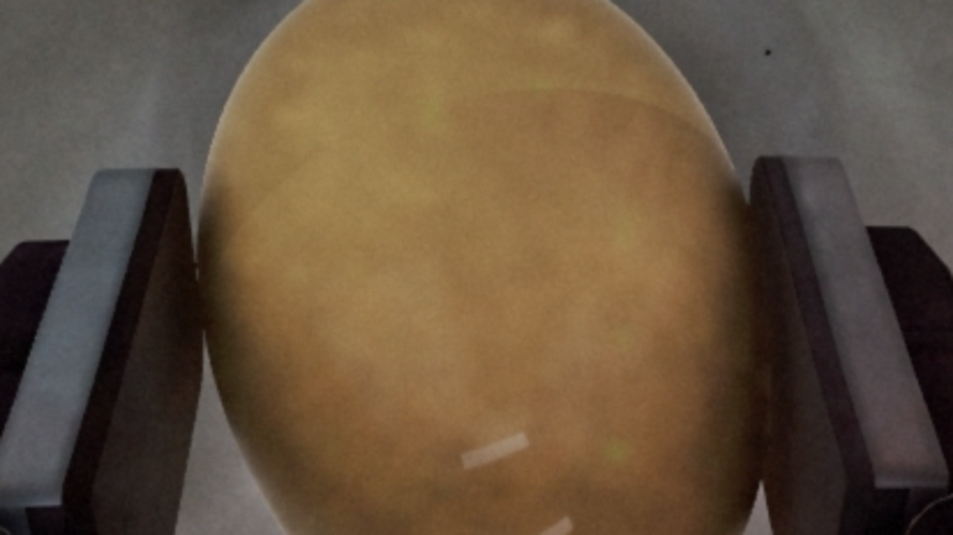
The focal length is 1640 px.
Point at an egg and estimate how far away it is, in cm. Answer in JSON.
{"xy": [543, 423], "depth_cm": 10.5}
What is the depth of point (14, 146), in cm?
19.3
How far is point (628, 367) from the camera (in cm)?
10.7
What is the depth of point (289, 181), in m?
0.12
